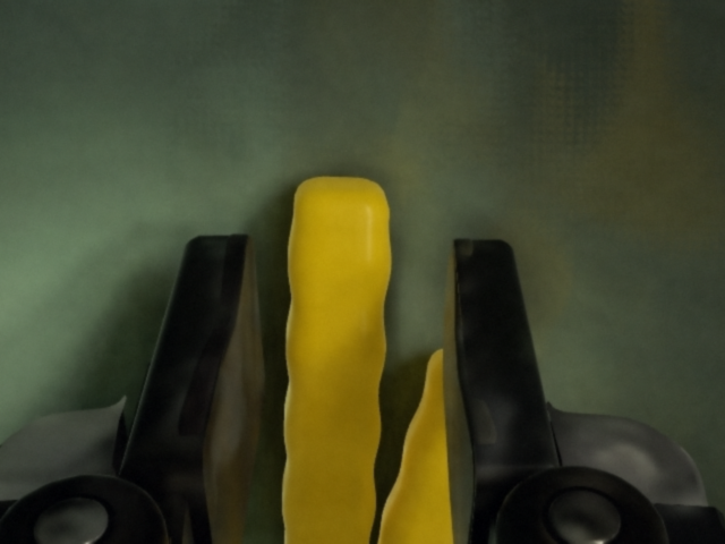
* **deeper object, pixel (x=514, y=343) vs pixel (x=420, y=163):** Pixel (x=420, y=163)
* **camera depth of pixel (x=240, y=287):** 96 mm
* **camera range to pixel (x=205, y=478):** 77 mm
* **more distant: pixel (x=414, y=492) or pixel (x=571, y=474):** Pixel (x=414, y=492)
